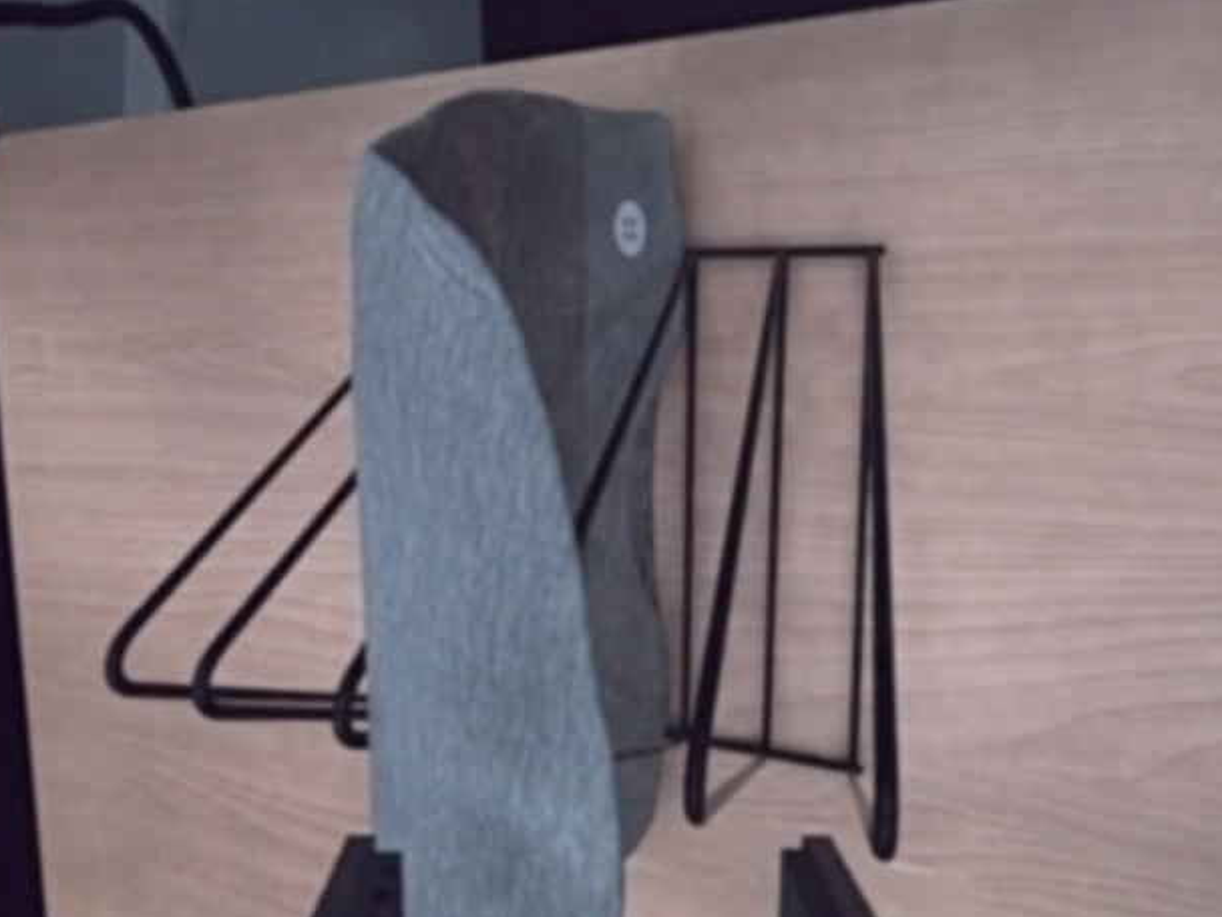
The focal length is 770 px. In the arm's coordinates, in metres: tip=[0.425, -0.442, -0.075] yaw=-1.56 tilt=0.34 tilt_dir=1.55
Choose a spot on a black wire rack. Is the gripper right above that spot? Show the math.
Black wire rack: at (700, 745)
Spot straight below the gripper: (609, 837)
Error right in the image ≈ 0.009 m
Error up in the image ≈ 0.004 m
Image right, in the arm's axes = (cos(yaw), sin(yaw)) = (cos(-1.56), sin(-1.56)) = (0.011, -1.000)
Image up, in the arm's axes = (-sin(yaw), cos(yaw)) = (1.000, 0.011)
Move = error right × image right + error up × image up = 0.009 × (0.011, -1.000) + 0.004 × (1.000, 0.011) = (0.004, -0.009) m
New position = tip + move = (0.425, -0.442) + (0.004, -0.009) = (0.429, -0.451) m
Length of the move = √(0.004² + (-0.009)²) = 0.010 m
Lined up (within 0.02 m)? 0.010 < 0.02, so yes
